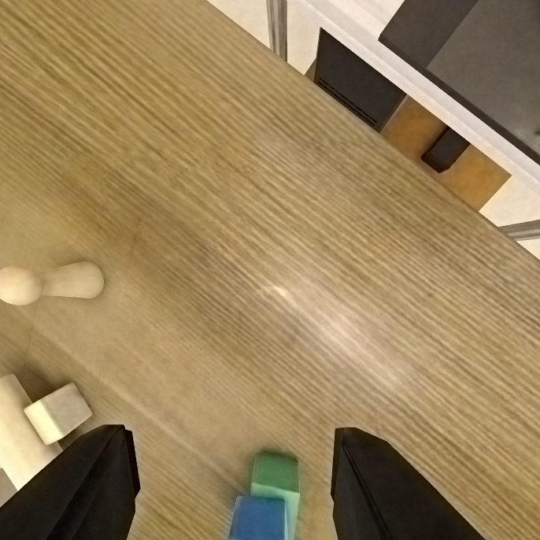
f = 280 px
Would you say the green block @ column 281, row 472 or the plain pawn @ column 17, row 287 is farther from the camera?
the green block

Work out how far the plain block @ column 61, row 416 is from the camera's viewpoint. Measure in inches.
approx. 6.3 inches

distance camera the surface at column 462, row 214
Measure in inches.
approx. 6.7 inches

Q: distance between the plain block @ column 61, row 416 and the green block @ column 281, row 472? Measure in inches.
approx. 5.9 inches

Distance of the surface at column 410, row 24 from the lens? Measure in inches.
approx. 6.8 inches

